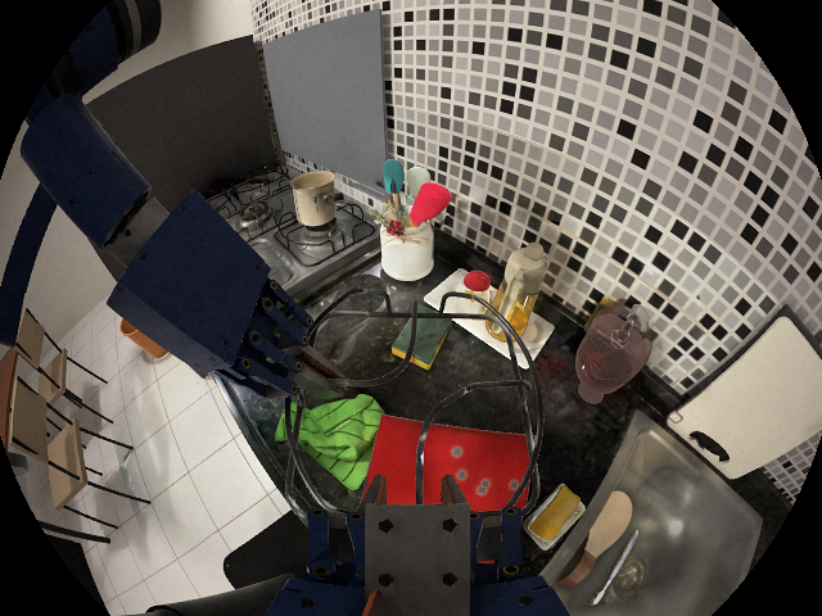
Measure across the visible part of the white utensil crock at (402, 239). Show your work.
Physical size ≈ 11.2 cm
Endpoints: (381, 246), (433, 231)
Size in pixels = √((433 - 381)² + (246 - 231)²) = 54 px
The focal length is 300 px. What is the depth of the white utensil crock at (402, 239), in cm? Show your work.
Depth = focal length × physical size / size in pixels = 300 × 11.2 / 54 = 62.2 cm
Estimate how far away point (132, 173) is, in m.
0.097
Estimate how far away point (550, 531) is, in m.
0.315
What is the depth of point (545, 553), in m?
0.302
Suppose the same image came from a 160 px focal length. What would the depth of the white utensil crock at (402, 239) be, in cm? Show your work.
Depth = focal length × physical size / size in pixels = 160 × 11.2 / 54 = 33.2 cm
